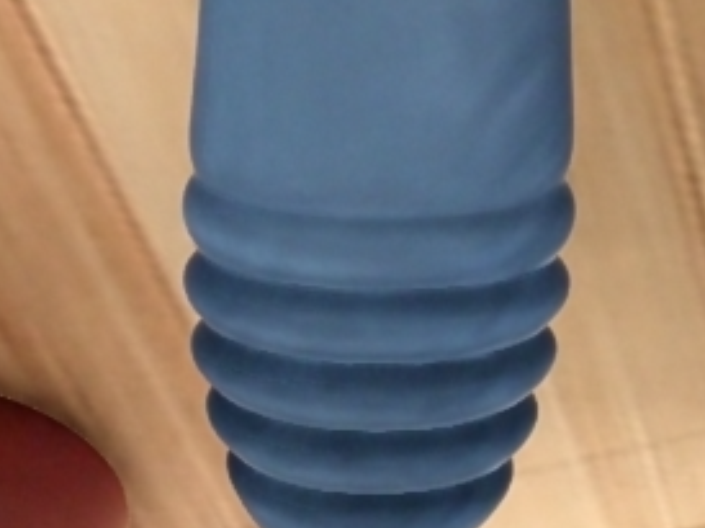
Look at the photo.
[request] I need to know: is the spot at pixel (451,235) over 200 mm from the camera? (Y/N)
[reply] N
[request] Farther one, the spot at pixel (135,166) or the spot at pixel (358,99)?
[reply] spot at pixel (135,166)
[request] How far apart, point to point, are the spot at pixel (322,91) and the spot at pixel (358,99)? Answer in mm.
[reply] 2
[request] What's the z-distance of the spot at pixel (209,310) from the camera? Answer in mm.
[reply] 113
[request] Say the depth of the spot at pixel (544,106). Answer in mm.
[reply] 106
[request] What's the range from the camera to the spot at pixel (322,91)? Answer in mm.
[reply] 103
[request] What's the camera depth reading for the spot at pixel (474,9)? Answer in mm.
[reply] 102
